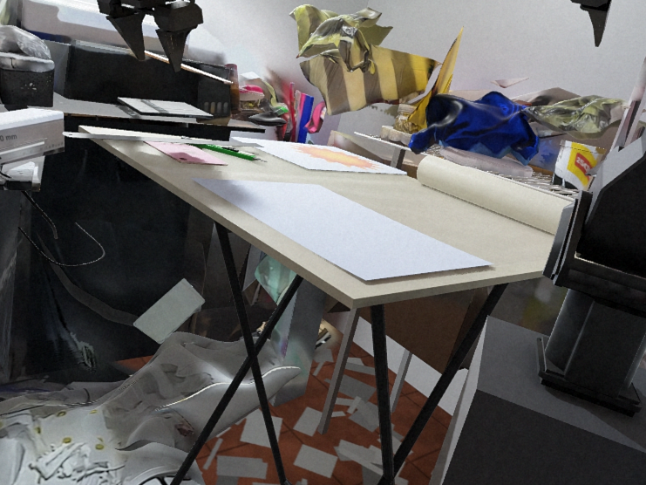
(1) How much deeper does the surface at 5,34 sit in the image than the white sheet at 363,246? Reply in plain English.
Solution: The difference in camera distance, the surface at 5,34 minus the white sheet at 363,246, is 539 millimetres.
(2) Which would the camera see as farther away: the cream paper roll at 482,193 or the surface at 101,466? Reply in plain English.
Solution: Of the cream paper roll at 482,193 and the surface at 101,466, the camera is farther from the surface at 101,466.
(3) Compared with the silver metal ruler at 162,140, is the shiny blue cloth at 478,119 closer to the camera? Return a boolean.
Solution: False
(4) Quick one: depth of the surface at 507,331? Reply in plain English.
Solution: Seen from the camera, the surface at 507,331 lies at a depth of 445 millimetres.
(5) Checking: how far is the yellow sheet at 444,79 from my camera right now? Reply in plain English.
Solution: The scene depth at the yellow sheet at 444,79 is 1140 millimetres.
